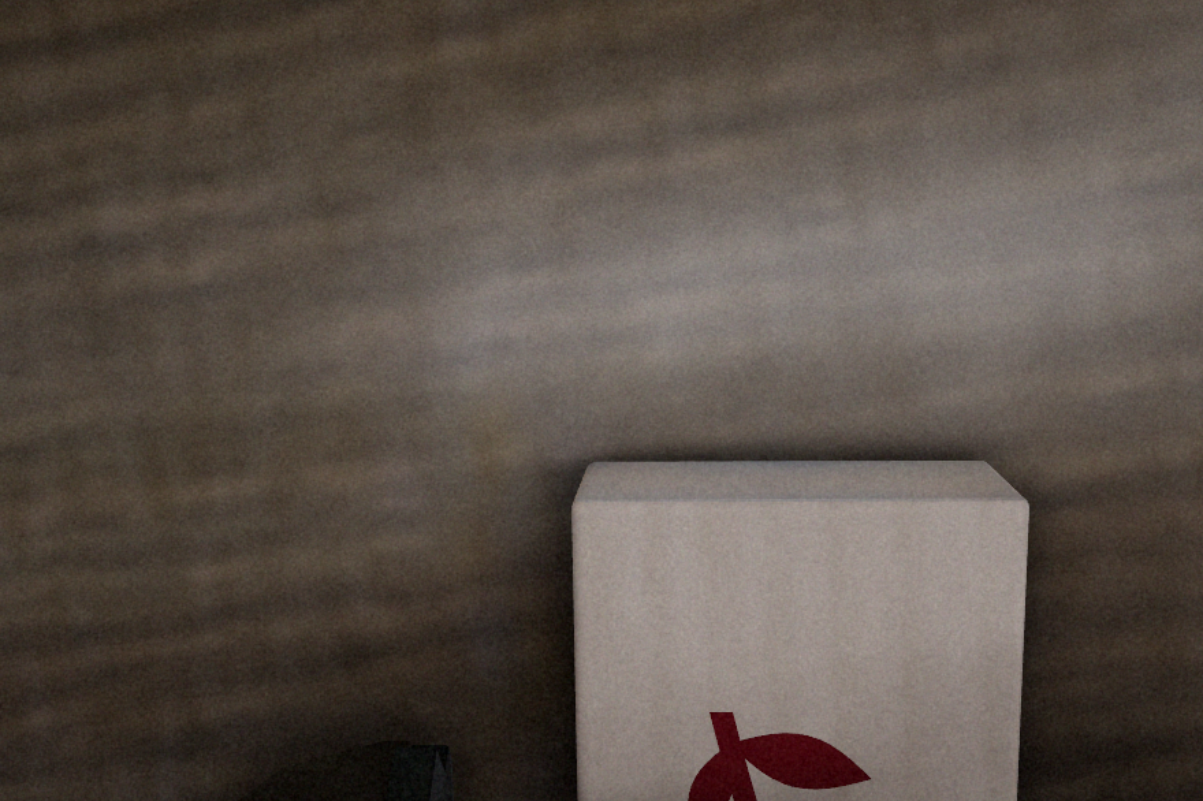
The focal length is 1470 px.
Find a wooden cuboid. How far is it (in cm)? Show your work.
Location: (755, 741)
Edge pixels: (576, 733), (1019, 733)
Span in pixels = 1019 - 576 = 443 px
True span ≈ 2.8 cm
Depth = focal length × true span / span in pixels = 1470 × 2.8 / 443 = 9.3 cm
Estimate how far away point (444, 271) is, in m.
0.103
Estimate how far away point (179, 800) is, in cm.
11.1
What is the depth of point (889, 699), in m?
0.094
